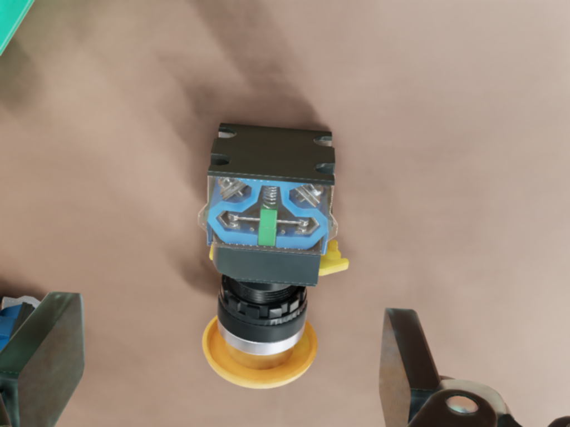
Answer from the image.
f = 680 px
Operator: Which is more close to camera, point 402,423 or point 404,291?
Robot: point 402,423
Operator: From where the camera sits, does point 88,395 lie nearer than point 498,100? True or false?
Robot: False.
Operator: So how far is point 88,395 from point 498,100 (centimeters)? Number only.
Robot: 20.2
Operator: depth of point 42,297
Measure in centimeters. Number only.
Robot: 25.1
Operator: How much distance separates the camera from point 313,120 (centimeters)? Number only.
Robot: 20.1
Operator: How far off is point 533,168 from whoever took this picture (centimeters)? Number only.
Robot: 20.9
